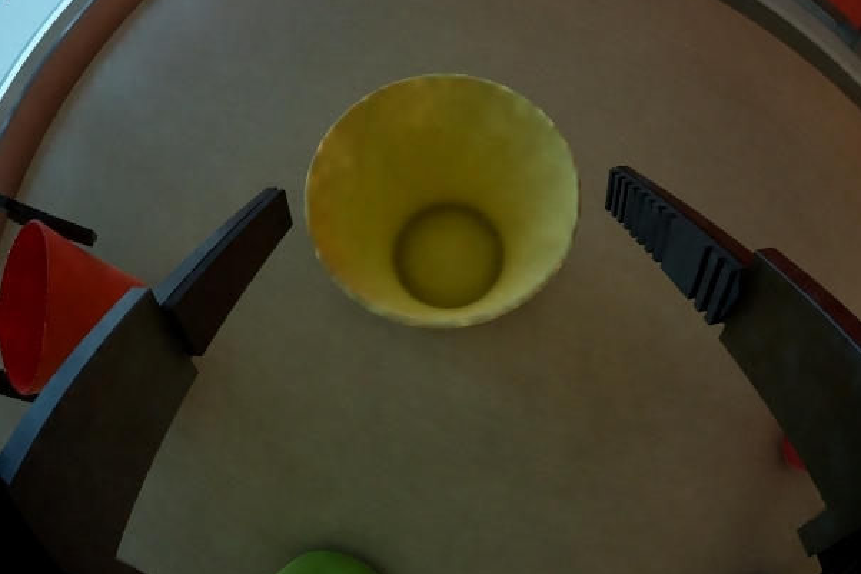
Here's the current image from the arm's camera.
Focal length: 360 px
**Question:** If we only count the gripper's forward direction, how far is the yellow plastic cup at (406, 176) from the fingertips? A rough figure will do.
**Answer:** Around 5 centimeters.

**Question:** What left-right shift would put the TCP in line with the spot at (544, 299)? A rough figure will do.
**Answer:** Right 5 centimeters.

**Question:** Horizontally speaking, is the yellow plastic cup at (406, 176) right of the tool tip? True or false?
**Answer:** False.

**Question:** Tell me the sideways offset of the spot at (286, 175) relative to the end effector. A rough figure will do.
**Answer:** Left 9 centimeters.

**Question:** Should you shift left or right to be lined up with the spot at (345, 361)?
**Answer:** Left.

**Question:** how far do I still have to push forward to be even with the spot at (345, 361)
A rough figure will do.
**Answer:** Around 2 centimeters.

**Question:** What's the distance from my viewpoint to the spot at (286, 175)? A rough figure will do.
**Answer:** Around 19 centimeters.

